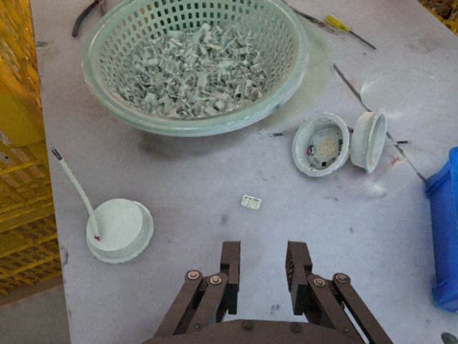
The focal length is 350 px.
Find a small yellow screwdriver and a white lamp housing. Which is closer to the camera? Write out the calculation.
Small yellow screwdriver: at (331, 21), depth ≈ 54.1 cm
White lamp housing: at (369, 153), depth ≈ 41.4 cm
Comparison: 41.4 < 54.1
Closer to the camera: white lamp housing
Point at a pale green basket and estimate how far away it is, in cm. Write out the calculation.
Position in the image: (122, 106)
Endpoints: (82, 68), (307, 68)
Span in pixels = 307 - 82 = 225 px
True span ≈ 24.5 cm
Distance from the camera = focal length * true span / span in pixels = 350 * 24.5 / 225 = 38.1 cm
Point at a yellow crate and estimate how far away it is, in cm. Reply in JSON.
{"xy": [40, 210], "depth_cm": 84.1}
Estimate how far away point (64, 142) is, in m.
0.449
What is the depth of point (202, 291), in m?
0.144
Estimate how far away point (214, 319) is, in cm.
13.5
